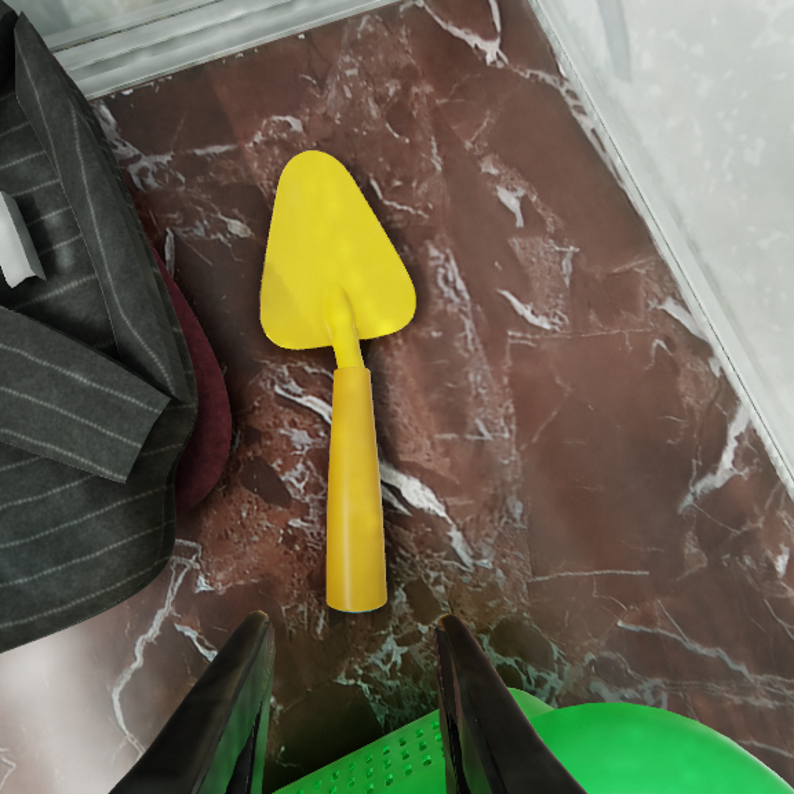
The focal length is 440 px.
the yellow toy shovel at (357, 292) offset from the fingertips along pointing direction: 0.146 m
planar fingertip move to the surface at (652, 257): right: 0.158 m; up: 0.059 m
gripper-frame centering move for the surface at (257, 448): left: 0.045 m; down: 0.019 m
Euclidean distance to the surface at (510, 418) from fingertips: 0.150 m
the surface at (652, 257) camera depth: 0.232 m
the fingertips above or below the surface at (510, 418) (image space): below
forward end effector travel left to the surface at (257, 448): 0.113 m
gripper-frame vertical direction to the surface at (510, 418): down
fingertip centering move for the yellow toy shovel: right: 0.002 m; up: 0.046 m
